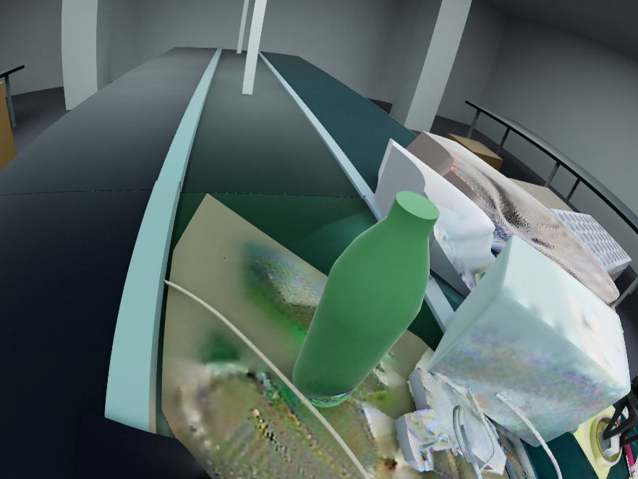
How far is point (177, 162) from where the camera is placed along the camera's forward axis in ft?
1.750

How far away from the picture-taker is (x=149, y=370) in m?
0.234

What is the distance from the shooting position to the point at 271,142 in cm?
75.3

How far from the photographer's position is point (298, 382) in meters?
0.259

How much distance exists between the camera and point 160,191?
0.447 metres

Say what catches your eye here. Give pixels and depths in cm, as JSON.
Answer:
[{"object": "green bottle", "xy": [382, 286], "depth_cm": 15.8}]

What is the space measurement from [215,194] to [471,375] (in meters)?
0.490

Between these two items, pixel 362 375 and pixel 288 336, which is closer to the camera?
pixel 362 375

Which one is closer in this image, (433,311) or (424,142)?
(433,311)

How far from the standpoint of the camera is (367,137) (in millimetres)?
942

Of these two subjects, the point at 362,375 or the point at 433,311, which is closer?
the point at 362,375

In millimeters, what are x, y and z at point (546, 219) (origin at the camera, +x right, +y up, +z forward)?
(469, 39, 489)

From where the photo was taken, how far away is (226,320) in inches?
10.84

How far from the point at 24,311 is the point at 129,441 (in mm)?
234

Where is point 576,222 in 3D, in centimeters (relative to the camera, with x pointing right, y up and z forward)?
(81.3, 5.0, 69.2)

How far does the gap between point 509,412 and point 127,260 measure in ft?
1.695

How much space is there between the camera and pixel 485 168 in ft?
2.095

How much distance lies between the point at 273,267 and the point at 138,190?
0.978 feet
